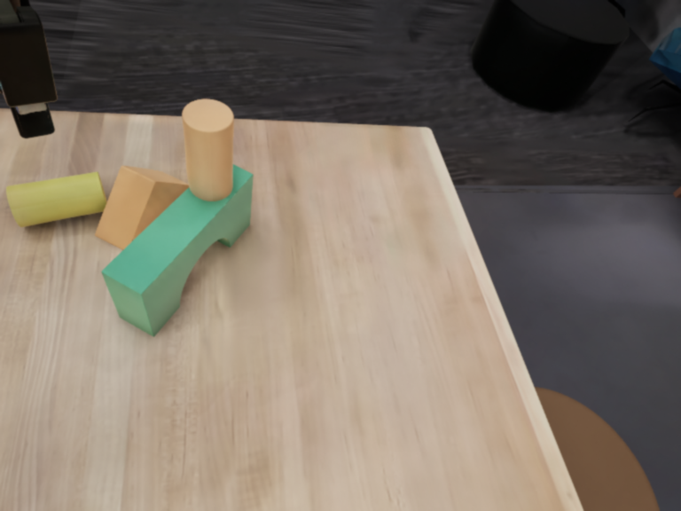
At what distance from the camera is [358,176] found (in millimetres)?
566

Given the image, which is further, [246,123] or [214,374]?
[246,123]

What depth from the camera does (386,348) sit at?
0.44 m

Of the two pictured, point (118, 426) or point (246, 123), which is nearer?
point (118, 426)

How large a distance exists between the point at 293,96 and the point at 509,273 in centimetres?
125.4

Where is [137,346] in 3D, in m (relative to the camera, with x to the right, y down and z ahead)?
(-0.172, 0.077, 0.396)

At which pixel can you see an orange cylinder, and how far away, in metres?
[208,178], 0.382 metres

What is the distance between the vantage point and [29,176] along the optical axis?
1.555ft

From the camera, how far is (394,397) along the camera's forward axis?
414 millimetres

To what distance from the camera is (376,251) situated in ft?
1.66

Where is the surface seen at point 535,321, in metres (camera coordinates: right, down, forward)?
(0.718, 0.244, 1.725)

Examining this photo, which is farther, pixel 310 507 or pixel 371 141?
pixel 371 141

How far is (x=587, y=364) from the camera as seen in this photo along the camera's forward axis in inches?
65.50

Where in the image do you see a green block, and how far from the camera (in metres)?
(144, 292), 0.346 metres

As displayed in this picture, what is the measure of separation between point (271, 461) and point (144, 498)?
0.305 feet

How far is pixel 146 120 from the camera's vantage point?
0.55m

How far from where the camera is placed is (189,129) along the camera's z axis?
34.6 centimetres

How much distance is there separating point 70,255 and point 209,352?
0.16 meters

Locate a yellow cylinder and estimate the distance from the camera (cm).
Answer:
(63,201), 42.8 cm

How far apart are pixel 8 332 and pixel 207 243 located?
0.17 meters
